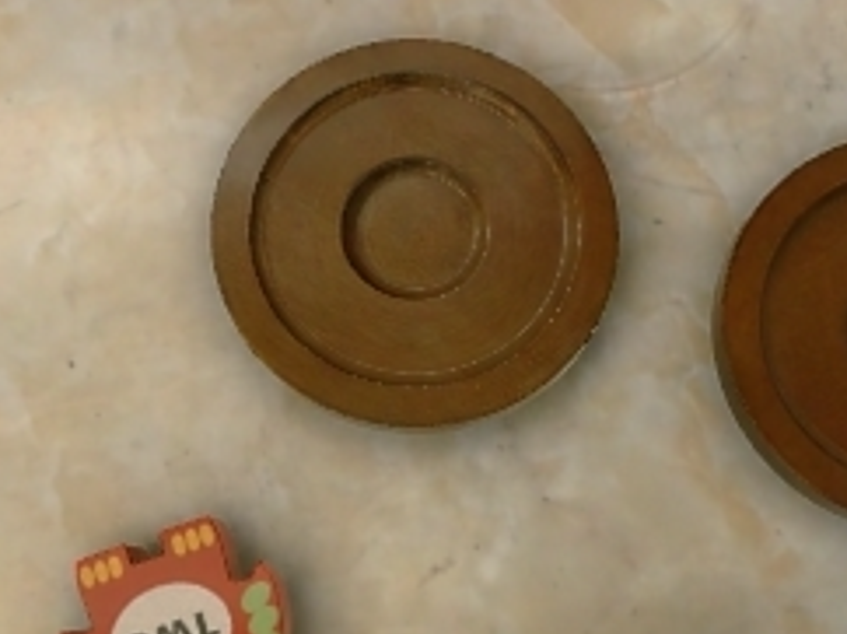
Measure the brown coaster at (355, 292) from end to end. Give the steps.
Physical size ≈ 11.0 cm
Opposite edges: (273, 377), (556, 94)
Size in pixels = √((556 − 273)² + (377 − 94)²) = 400 px
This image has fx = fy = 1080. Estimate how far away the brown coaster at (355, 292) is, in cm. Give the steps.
Distance from the camera = focal length × physical size / size in pixels = 1080 × 11.0 / 400 = 29.7 cm
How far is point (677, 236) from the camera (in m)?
0.305
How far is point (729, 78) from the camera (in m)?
0.314
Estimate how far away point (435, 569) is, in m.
0.286
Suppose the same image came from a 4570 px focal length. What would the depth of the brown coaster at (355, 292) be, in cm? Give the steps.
Distance from the camera = focal length × physical size / size in pixels = 4570 × 11.0 / 400 = 125.7 cm
